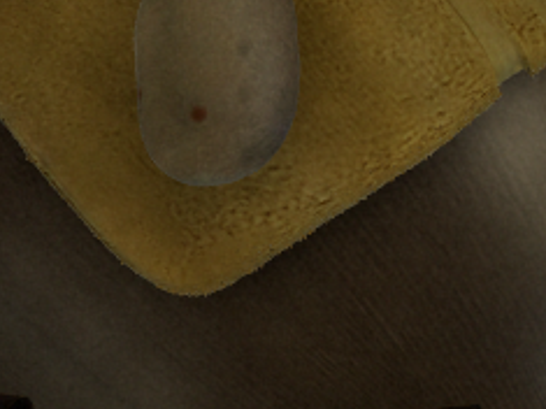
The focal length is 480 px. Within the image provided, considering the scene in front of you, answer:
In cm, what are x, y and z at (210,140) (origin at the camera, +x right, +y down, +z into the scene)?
(-1.3, -1.3, 9.8)

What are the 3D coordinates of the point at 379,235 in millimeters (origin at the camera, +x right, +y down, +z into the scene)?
(39, 11, 171)

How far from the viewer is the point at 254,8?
95 millimetres

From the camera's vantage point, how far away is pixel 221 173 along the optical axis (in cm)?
10.5

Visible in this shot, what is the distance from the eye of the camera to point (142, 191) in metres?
0.134

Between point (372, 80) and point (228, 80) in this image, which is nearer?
point (228, 80)

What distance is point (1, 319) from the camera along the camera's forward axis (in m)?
0.187

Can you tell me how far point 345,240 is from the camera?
0.565 feet

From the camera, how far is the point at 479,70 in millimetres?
131

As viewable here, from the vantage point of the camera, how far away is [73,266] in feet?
0.582

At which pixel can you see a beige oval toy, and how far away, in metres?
[194, 17], 0.092 metres

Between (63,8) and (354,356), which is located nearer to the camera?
(63,8)

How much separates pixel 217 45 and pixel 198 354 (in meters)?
0.135

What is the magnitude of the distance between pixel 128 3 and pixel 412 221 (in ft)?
0.394

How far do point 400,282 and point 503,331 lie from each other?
0.055 meters

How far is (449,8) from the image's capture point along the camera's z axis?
5.00 inches

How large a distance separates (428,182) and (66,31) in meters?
0.129

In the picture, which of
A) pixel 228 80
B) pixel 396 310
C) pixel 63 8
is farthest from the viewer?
pixel 396 310
